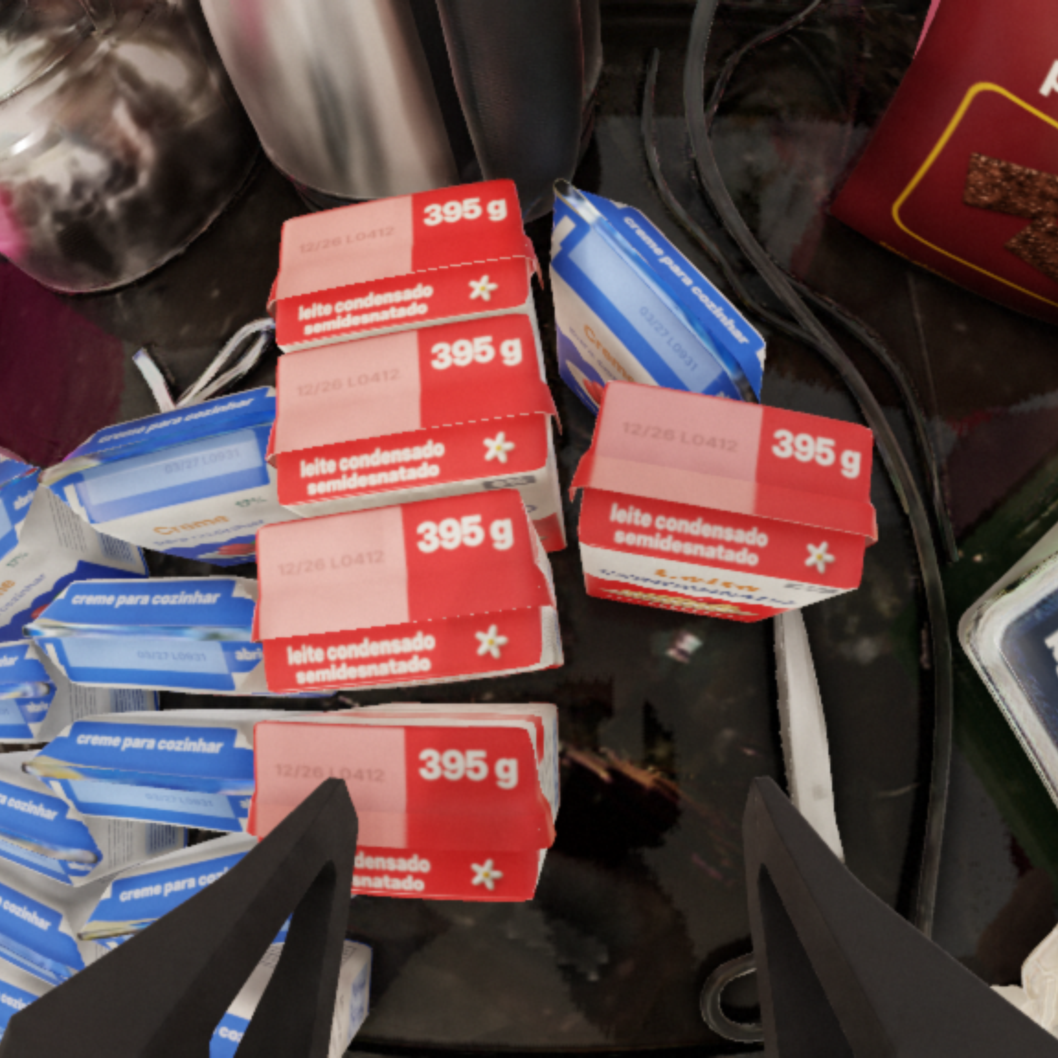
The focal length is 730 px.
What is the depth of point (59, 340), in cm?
29.8
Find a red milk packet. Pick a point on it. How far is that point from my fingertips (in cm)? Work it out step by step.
Where the fingertips would meet: pixel (543, 806), depth: about 12.3 cm
Red milk packet: pixel (794, 522), depth: about 15.9 cm
Ahead = object depth - fingertip depth = 15.9 - 12.3 = 3.6 cm
Right of the fingertips: about 5.4 cm
Down from the fingertips: about -5.1 cm
Straight-line distance = sqrt(ahead^2 + right^2 + down^2) = sqrt(3.6^2 + 5.4^2 + (-5.1)^2) = 8.3 cm
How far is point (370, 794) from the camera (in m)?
0.15
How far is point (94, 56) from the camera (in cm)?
20.4
